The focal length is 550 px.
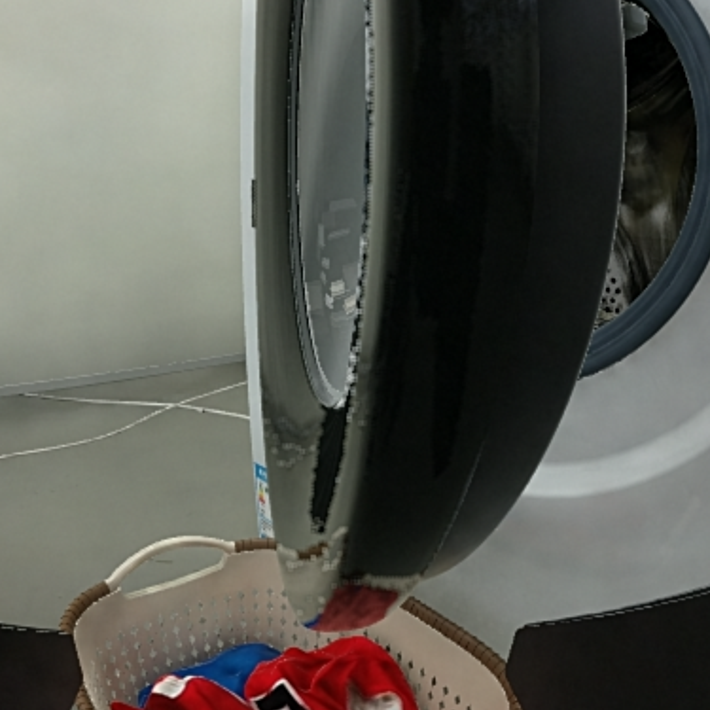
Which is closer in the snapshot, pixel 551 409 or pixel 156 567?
pixel 551 409

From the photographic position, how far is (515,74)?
6.1cm

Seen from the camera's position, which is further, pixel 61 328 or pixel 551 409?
pixel 61 328

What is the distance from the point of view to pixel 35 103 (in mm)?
933

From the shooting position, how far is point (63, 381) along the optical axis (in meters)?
1.105

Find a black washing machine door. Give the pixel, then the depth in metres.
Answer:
[462, 201], 0.066 metres

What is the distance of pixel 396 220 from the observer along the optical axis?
0.068m

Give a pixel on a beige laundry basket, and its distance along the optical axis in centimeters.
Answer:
(241, 565), 45.1 centimeters

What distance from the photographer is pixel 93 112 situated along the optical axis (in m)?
1.025

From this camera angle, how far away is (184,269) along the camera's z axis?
4.116 ft

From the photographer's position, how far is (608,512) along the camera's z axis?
31.7 cm

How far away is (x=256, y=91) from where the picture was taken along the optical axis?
45.7 centimetres

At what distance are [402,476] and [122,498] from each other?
32.41 inches

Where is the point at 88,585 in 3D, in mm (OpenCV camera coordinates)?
(-307, 289, 574)

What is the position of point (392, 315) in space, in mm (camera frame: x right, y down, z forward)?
(5, -5, 74)

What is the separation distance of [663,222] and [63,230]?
1.099 metres

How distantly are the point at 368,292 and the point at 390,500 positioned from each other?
0.116 ft

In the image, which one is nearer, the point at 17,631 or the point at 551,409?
the point at 17,631

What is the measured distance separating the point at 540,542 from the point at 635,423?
0.106 m
